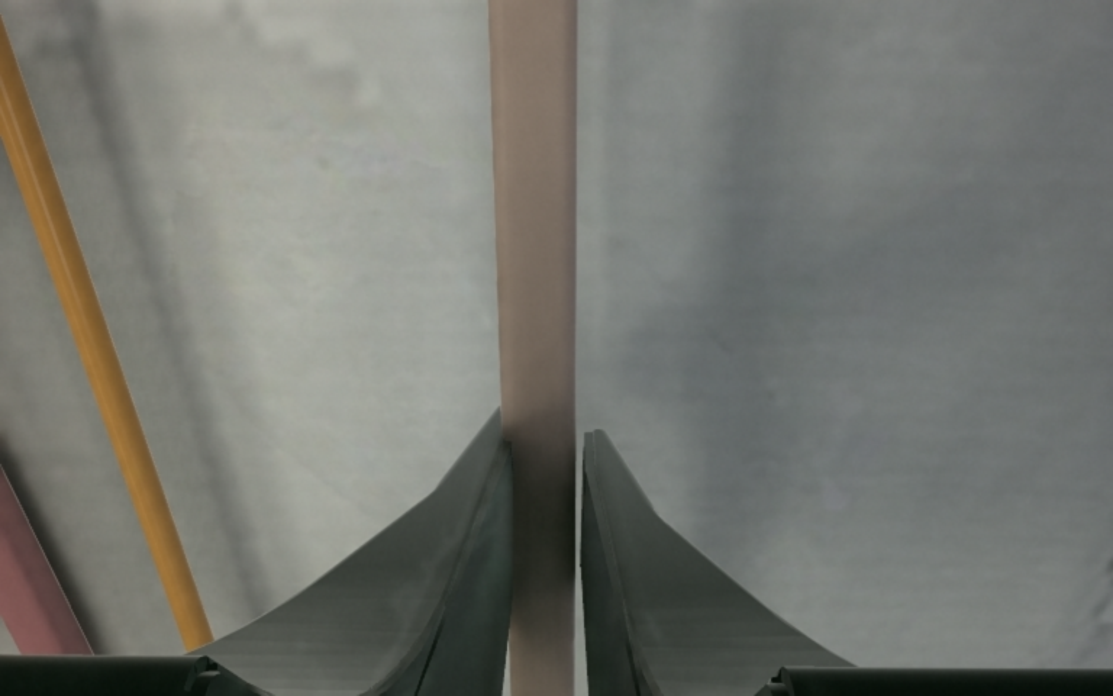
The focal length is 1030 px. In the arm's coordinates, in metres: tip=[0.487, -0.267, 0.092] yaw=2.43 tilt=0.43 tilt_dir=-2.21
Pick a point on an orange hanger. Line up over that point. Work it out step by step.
Orange hanger: at (86, 329)
Going straight down, the gripper lands at: (551, 329)
Offset right in the image ≈ -0.067 m
Offset up in the image ≈ 0.007 m
Image right, in the arm's axes = (cos(yaw), sin(yaw)) = (cos(2.43), sin(2.43)) = (-0.757, 0.653)
Image up, in the arm's axes = (-sin(yaw), cos(yaw)) = (-0.653, -0.757)
Move = offset right · image right + offset up · image up = -0.067 · (-0.757, 0.653) + 0.007 · (-0.653, -0.757) = (0.046, -0.049) m
Target = tip + move = (0.487, -0.267) + (0.046, -0.049) = (0.533, -0.316) m
Length of the move = √(0.046² + (-0.049)²) = 0.067 m
Lined up already (within 0.02 m)? 0.067 ≥ 0.02, so no
